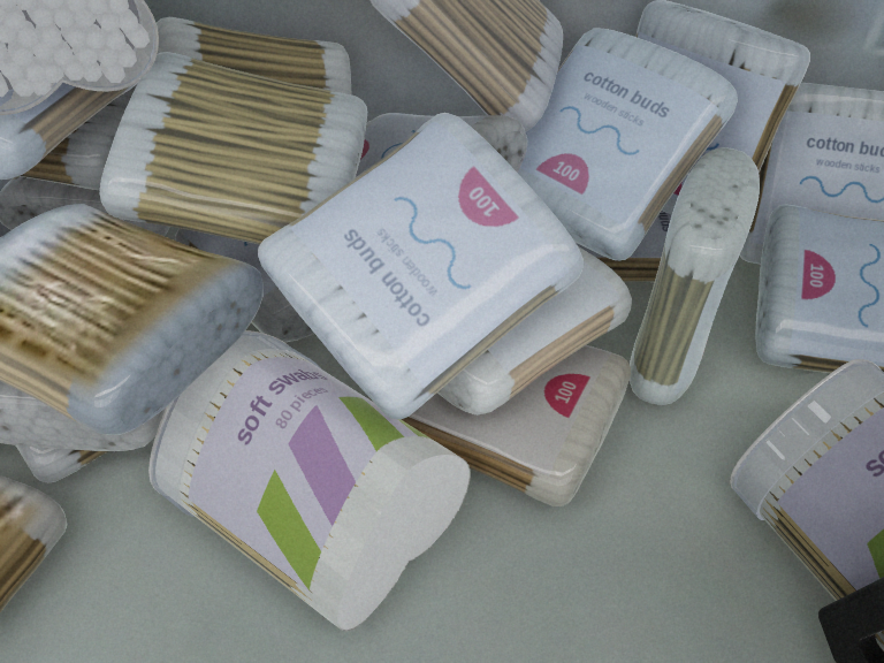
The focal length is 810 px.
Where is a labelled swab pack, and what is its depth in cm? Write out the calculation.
Pixel: (365, 276)
Edge pixels: (320, 340), (521, 177)
Size in the image = √((521 − 320)² + (340 − 177)²) = 259 px
True size ≈ 7.4 cm
Distance from the camera = focal length × true size / size in the image = 810 × 7.4 / 259 = 23.1 cm
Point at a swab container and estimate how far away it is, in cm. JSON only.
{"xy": [370, 502], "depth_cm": 20.8}
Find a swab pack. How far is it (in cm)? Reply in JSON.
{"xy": [75, 276], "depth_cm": 22.6}
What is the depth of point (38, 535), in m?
0.229
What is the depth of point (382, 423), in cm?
22.6
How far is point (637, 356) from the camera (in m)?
0.290
